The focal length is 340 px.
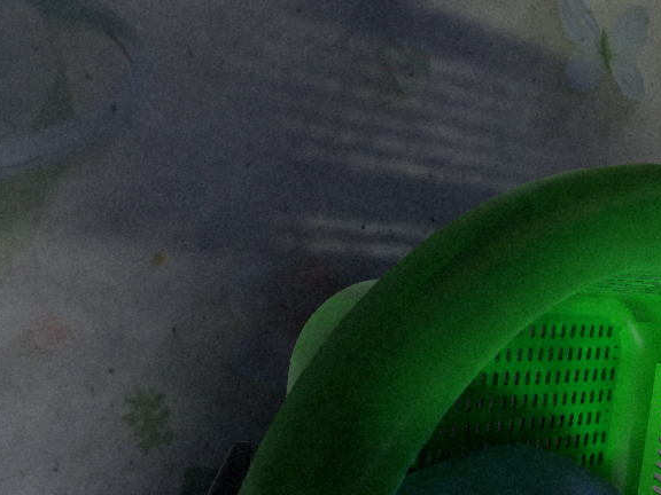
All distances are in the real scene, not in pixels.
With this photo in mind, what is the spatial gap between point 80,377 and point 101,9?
0.607 feet

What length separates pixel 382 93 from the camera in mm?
222

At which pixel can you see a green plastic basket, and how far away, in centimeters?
(593, 224), 4.7 centimeters

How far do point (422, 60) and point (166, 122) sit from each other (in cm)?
16.9

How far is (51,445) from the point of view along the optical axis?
0.486 ft

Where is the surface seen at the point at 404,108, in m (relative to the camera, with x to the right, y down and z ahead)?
(0.046, -0.090, 0.228)

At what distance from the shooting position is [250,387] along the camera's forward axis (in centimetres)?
18.7

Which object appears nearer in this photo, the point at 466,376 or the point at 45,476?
the point at 466,376

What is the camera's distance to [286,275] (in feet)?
0.64

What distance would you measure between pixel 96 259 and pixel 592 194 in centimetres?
18.5

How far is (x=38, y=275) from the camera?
0.481 ft

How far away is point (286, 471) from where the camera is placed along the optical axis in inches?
1.44

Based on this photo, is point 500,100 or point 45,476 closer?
point 45,476

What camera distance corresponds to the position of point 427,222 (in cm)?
23.4

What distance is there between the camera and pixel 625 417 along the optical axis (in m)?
0.21

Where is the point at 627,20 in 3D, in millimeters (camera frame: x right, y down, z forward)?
(240, -187, 314)

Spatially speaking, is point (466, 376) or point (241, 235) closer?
point (466, 376)

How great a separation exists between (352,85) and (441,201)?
9.5 centimetres
